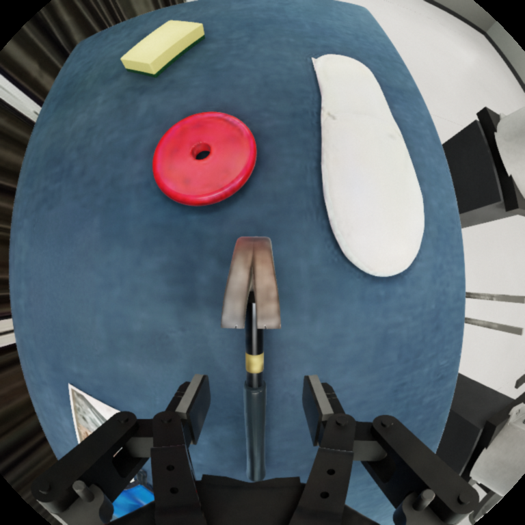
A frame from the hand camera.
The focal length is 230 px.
From the end effector fingertips to the yellow sponge at pixel (153, 46) it is three hundred seventy-two millimetres.
In the gripper's frame, the red round disc at pixel (204, 181) sits relative to its pointing line, up or down, at one hundred thirty-four millimetres up.
In the camera picture, the jaws need to travel toward the white shoe insole at pixel (361, 200) by going up.
In this image, the white shoe insole at pixel (361, 200) sits on the gripper's right.
Per the wrist feed, pointing the jaws at the surface at (40, 200) needs a move up.
To grasp the red round disc at pixel (204, 181), the jaws have to slide left.
The surface at (443, 427) lies to the gripper's right.
